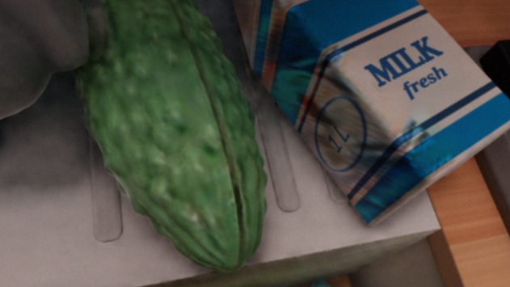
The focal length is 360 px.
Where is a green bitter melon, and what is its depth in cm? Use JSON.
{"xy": [132, 97], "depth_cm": 8.1}
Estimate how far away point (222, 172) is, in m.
0.083
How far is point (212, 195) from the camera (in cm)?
8.1
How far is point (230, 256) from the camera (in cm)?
8.4
